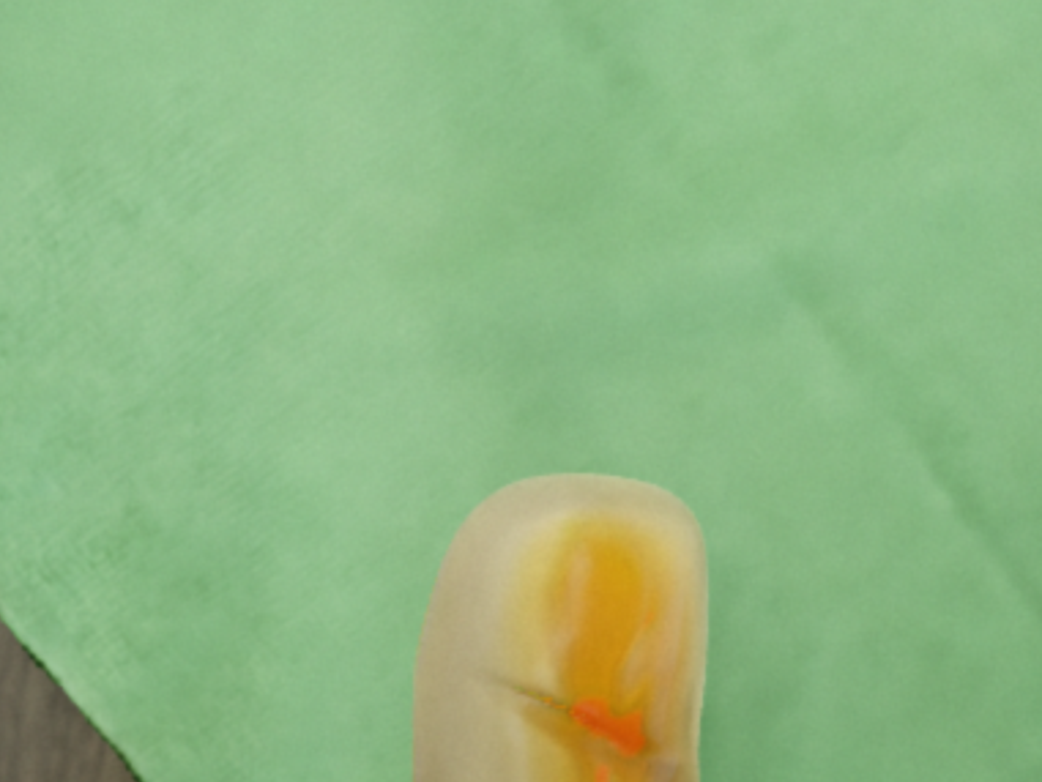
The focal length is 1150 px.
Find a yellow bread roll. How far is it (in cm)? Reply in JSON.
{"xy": [559, 572], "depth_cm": 12.0}
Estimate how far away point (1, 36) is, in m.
0.20
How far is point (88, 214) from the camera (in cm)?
20.1
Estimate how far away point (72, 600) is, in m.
0.21
